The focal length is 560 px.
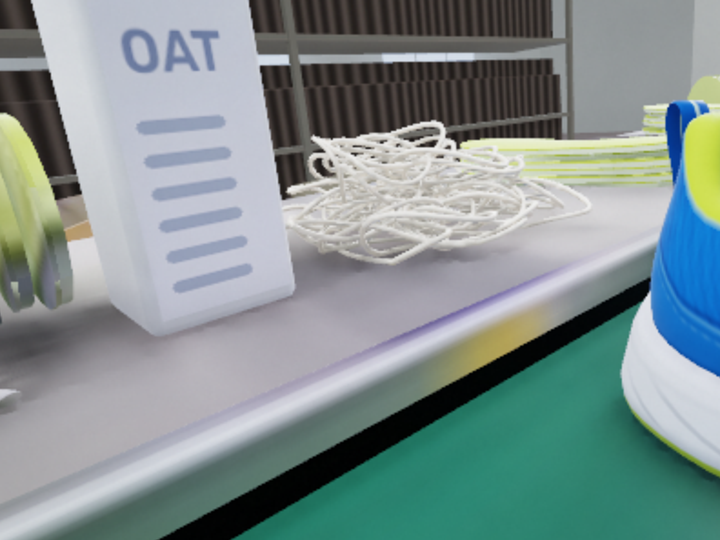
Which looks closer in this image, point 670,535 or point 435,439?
point 670,535

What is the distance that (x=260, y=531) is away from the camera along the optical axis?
109 mm

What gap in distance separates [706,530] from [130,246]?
0.448 ft

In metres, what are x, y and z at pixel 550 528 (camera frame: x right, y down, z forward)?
(0.034, 0.047, 0.097)

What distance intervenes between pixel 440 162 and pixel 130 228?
11.7 cm

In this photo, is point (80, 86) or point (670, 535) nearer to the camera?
point (670, 535)

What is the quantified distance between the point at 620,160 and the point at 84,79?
0.245 meters

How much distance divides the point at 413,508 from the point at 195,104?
10.7 centimetres

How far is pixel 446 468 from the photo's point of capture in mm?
118

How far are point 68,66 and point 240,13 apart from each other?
4.3cm

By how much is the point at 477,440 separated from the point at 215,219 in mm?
87

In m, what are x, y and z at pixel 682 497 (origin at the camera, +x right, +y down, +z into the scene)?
(0.061, 0.043, 0.098)

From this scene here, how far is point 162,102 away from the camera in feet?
0.459

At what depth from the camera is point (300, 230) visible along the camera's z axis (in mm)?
198

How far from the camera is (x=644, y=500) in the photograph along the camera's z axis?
0.099m

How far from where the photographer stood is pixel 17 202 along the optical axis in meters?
0.130

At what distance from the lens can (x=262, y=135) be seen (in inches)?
6.11

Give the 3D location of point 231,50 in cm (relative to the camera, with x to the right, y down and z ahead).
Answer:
(-3.2, -5.6, 14.7)

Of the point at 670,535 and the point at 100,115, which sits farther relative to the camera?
the point at 100,115

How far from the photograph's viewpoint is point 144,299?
147 mm

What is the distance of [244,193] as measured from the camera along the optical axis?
15.5 cm
